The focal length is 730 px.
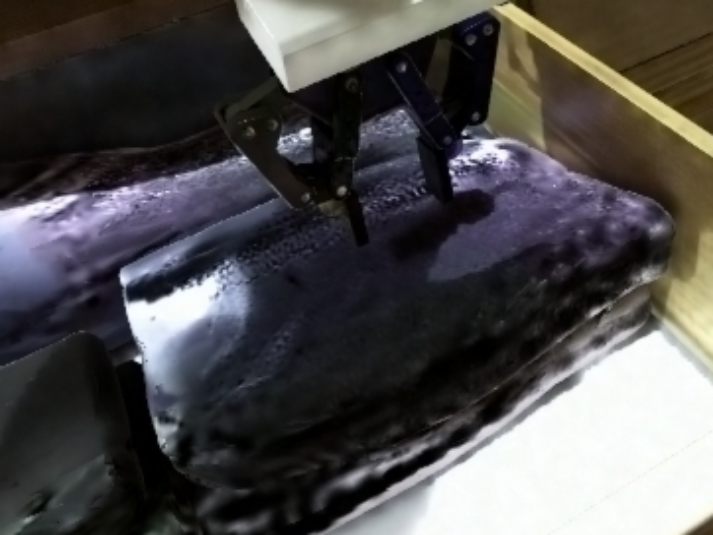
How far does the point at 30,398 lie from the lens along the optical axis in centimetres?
40.8

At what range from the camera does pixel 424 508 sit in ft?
1.307

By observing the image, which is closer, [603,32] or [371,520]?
[371,520]

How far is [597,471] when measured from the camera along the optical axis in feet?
1.269

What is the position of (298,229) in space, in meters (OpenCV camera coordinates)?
(-0.033, -0.024, 0.453)

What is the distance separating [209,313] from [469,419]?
15.7 centimetres

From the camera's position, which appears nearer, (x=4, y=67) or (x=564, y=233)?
(x=564, y=233)

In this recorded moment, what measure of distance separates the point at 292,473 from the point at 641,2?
508 millimetres

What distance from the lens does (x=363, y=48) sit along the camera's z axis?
22.3 centimetres

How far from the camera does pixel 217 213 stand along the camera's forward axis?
0.491 metres

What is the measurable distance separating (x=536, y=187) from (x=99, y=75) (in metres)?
0.324

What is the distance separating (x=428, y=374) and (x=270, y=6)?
0.214m

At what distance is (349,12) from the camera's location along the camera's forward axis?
21.3cm

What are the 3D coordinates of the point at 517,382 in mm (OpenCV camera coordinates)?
(91, 65, 407)

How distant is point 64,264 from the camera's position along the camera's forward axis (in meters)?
0.466

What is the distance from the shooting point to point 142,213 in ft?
1.589

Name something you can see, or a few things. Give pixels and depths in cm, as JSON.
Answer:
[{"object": "dark folded clothes", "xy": [312, 355], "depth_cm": 39.1}]

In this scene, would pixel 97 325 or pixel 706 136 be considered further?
pixel 97 325
